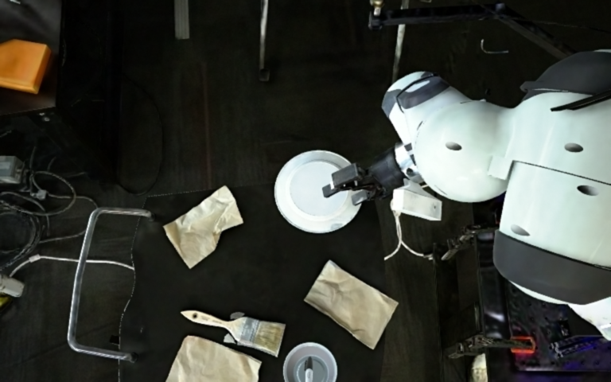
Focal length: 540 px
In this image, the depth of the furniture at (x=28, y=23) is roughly 1.52 m.
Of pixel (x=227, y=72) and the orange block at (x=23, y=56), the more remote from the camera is pixel (x=227, y=72).
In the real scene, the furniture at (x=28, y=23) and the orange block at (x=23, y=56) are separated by 0.14 m, point to point.
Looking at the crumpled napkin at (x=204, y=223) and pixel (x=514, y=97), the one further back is pixel (x=514, y=97).
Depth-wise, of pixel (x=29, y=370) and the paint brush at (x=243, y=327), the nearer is the paint brush at (x=243, y=327).
